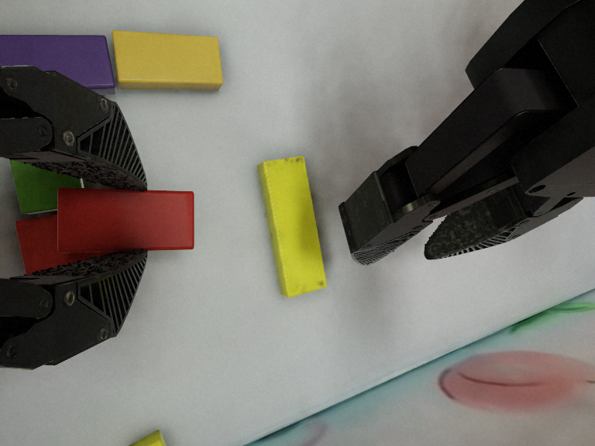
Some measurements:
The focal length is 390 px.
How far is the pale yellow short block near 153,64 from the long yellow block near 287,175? 103 millimeters.
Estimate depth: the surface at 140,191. 191 millimeters.
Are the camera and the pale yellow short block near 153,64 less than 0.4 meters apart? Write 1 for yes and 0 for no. 1
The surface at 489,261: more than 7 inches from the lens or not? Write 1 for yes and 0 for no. 1
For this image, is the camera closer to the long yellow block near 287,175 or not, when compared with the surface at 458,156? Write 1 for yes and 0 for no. 0
